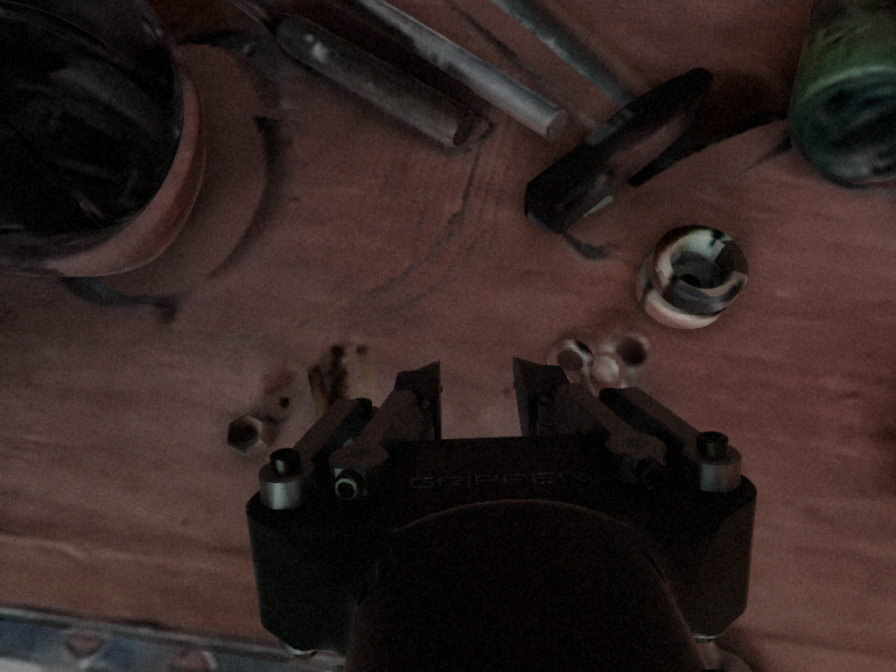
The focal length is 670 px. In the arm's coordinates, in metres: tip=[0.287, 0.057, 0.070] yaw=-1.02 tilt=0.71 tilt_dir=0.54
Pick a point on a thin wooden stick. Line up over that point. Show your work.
Thin wooden stick: pixel (318, 383)
Where the gripper would land: (473, 400)
Gap right in the picture ≈ -0.062 m
Gap up in the picture ≈ 0.008 m
Picture right, in the arm's axes = (cos(yaw), sin(yaw)) = (cos(-1.02), sin(-1.02)) = (0.523, -0.852)
Picture up, in the arm's axes = (-sin(yaw), cos(yaw)) = (0.852, 0.523)
Move = gap right · picture right + gap up · picture up = -0.062 · (0.523, -0.852) + 0.008 · (0.852, 0.523) = (-0.026, 0.057) m
New position = tip + move = (0.287, 0.057) + (-0.026, 0.057) = (0.261, 0.114) m
Length of the move = √((-0.026)² + 0.057²) = 0.063 m
Already lined up (within 0.02 m)? 0.063 ≥ 0.02, so no
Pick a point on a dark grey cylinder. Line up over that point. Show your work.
Dark grey cylinder: pixel (416, 97)
Where the gripper would land: (473, 400)
Gap right in the picture ≈ -0.020 m
Gap up in the picture ≈ 0.146 m
Picture right, in the arm's axes = (cos(yaw), sin(yaw)) = (cos(-1.02), sin(-1.02)) = (0.523, -0.852)
Picture up, in the arm's axes = (-sin(yaw), cos(yaw)) = (0.852, 0.523)
Move = gap right · picture right + gap up · picture up = -0.020 · (0.523, -0.852) + 0.146 · (0.852, 0.523) = (0.114, 0.093) m
New position = tip + move = (0.287, 0.057) + (0.114, 0.093) = (0.401, 0.150) m
Length of the move = √(0.114² + 0.093²) = 0.147 m
Already lined up (within 0.02 m)? 0.147 ≥ 0.02, so no
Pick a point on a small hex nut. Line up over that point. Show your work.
Small hex nut: pixel (242, 427)
Where the gripper would land: (473, 400)
Gap right in the picture ≈ -0.090 m
Gap up in the picture ≈ -0.011 m
Picture right, in the arm's axes = (cos(yaw), sin(yaw)) = (cos(-1.02), sin(-1.02)) = (0.523, -0.852)
Picture up, in the arm's axes = (-sin(yaw), cos(yaw)) = (0.852, 0.523)
Move = gap right · picture right + gap up · picture up = -0.090 · (0.523, -0.852) + (-0.011) · (0.852, 0.523) = (-0.056, 0.071) m
New position = tip + move = (0.287, 0.057) + (-0.056, 0.071) = (0.231, 0.128) m
Length of the move = √((-0.056)² + 0.071²) = 0.090 m
Already lined up (within 0.02 m)? 0.090 ≥ 0.02, so no
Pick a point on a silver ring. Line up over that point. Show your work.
Silver ring: pixel (657, 304)
Where the gripper would land: (473, 400)
Gap right in the picture ≈ 0.078 m
Gap up in the picture ≈ 0.035 m
Picture right, in the arm's axes = (cos(yaw), sin(yaw)) = (cos(-1.02), sin(-1.02)) = (0.523, -0.852)
Picture up, in the arm's axes = (-sin(yaw), cos(yaw)) = (0.852, 0.523)
Move = gap right · picture right + gap up · picture up = 0.078 · (0.523, -0.852) + 0.035 · (0.852, 0.523) = (0.071, -0.048) m
New position = tip + move = (0.287, 0.057) + (0.071, -0.048) = (0.358, 0.009) m
Length of the move = √(0.071² + (-0.048)²) = 0.086 m
Already lined up (within 0.02 m)? 0.086 ≥ 0.02, so no
